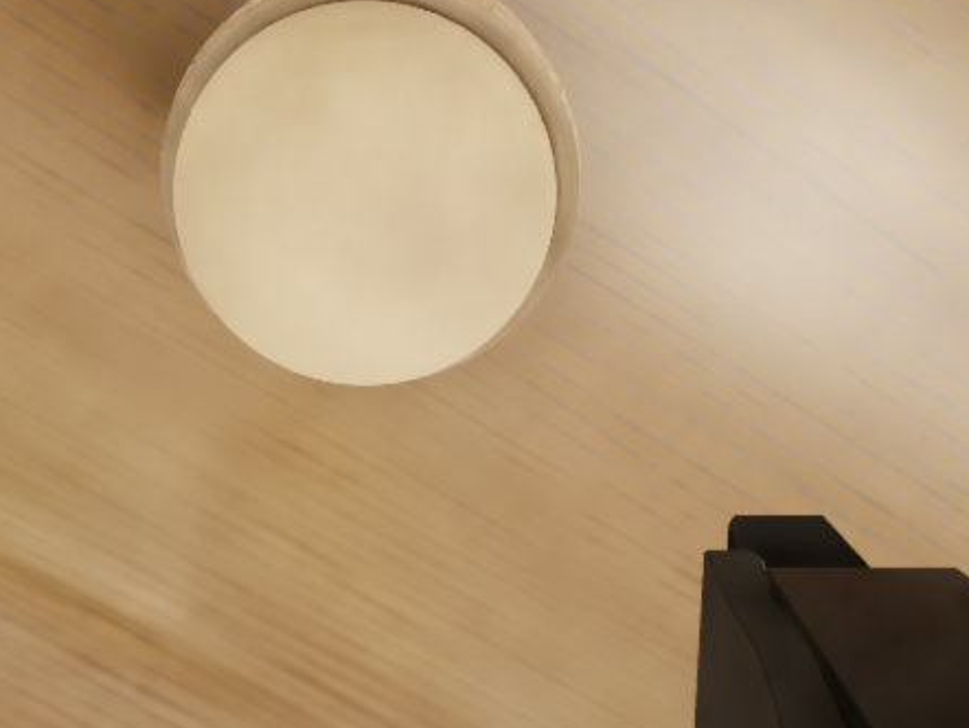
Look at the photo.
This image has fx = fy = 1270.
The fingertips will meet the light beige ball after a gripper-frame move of one centimetre to the right, two centimetres up and five centimetres forward.
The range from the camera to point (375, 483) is twenty-two centimetres.
